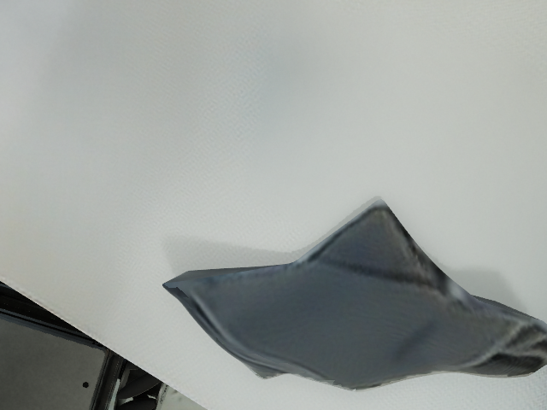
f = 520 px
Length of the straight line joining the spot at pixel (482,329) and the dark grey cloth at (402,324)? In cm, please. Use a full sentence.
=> Taking depth into account, the spot at pixel (482,329) and the dark grey cloth at (402,324) are 3.6 centimetres apart.
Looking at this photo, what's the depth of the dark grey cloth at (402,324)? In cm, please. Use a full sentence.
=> In this image, the depth of the dark grey cloth at (402,324) is roughly 24.5 centimetres.
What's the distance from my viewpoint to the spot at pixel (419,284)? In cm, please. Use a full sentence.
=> The spot at pixel (419,284) has a depth from the camera of 25.0 centimetres.
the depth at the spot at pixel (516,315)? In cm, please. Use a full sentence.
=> In this image, the depth of the spot at pixel (516,315) is roughly 23.8 centimetres.
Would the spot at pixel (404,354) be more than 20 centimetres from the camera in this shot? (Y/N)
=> Y
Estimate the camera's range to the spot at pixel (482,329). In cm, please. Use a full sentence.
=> The estimated depth of the spot at pixel (482,329) from the camera is 23.6 centimetres.
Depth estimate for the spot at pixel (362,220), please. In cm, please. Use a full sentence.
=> As far as I can tell, the spot at pixel (362,220) is 26.5 centimetres from the camera.
